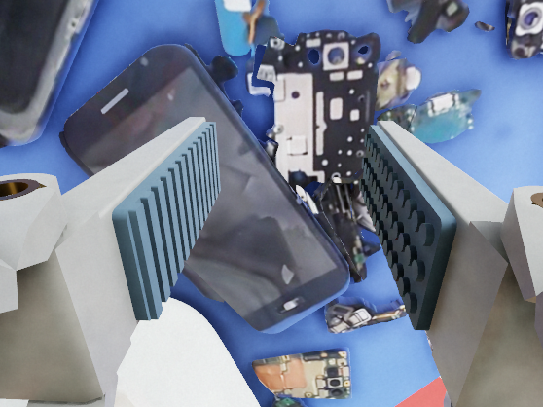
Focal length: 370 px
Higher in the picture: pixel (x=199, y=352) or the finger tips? In the picture, the finger tips appear higher than pixel (x=199, y=352).
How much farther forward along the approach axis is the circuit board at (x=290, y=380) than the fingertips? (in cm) It's 6.1 cm.
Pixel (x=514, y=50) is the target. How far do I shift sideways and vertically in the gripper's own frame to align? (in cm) You'd move 8.5 cm right and 2.4 cm up.
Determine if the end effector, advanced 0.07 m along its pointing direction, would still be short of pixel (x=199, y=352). no
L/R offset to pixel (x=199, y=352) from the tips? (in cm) It's 4.5 cm left.
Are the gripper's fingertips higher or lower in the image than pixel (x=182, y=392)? The gripper's fingertips are higher in the image.
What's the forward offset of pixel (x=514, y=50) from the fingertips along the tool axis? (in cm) Roughly 6.4 cm ahead of the tips.
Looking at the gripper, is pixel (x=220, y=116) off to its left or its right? Left, no doubt.
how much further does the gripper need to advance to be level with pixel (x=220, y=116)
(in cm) 5.8 cm ahead.
